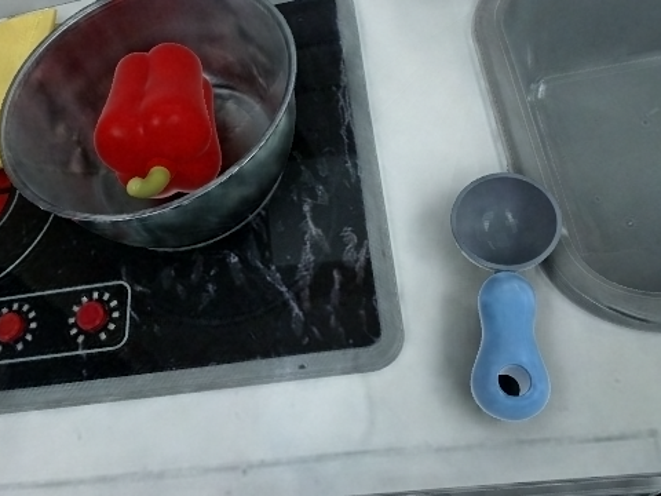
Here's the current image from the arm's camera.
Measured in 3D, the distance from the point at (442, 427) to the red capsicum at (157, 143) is 142 mm.
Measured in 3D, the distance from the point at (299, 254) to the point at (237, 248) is 26 mm.
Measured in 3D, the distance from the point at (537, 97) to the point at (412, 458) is 218 mm.
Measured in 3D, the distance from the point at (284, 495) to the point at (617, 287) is 132 mm.
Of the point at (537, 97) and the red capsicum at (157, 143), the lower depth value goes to the red capsicum at (157, 143).
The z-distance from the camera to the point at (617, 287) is 209 mm.
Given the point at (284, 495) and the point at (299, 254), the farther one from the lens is the point at (299, 254).
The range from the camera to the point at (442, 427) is 201 mm.
